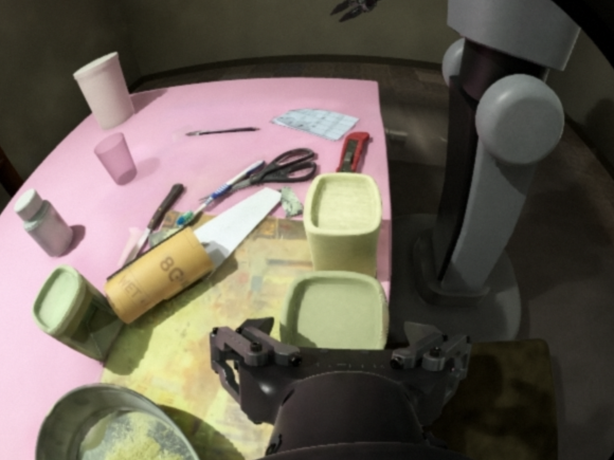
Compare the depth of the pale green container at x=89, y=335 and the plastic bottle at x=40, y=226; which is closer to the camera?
the pale green container
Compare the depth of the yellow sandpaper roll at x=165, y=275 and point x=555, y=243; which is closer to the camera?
the yellow sandpaper roll at x=165, y=275
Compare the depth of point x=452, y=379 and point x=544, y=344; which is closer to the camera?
point x=452, y=379
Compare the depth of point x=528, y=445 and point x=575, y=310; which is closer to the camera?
point x=528, y=445
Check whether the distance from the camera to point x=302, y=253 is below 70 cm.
yes
